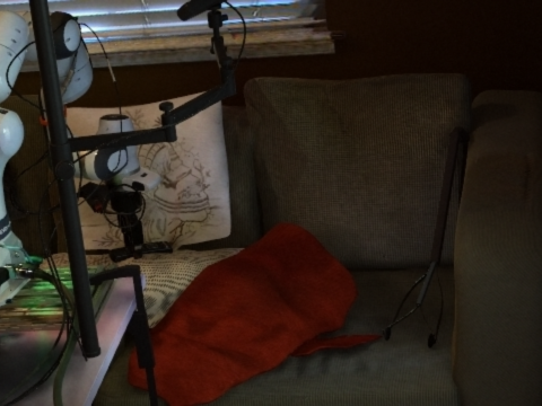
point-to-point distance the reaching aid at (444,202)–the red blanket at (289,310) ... 0.45 m
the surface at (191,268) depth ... 4.48 m
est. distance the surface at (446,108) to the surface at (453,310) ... 0.50 m
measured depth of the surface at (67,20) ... 4.05 m
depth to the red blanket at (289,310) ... 4.41 m
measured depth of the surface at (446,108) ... 4.62 m
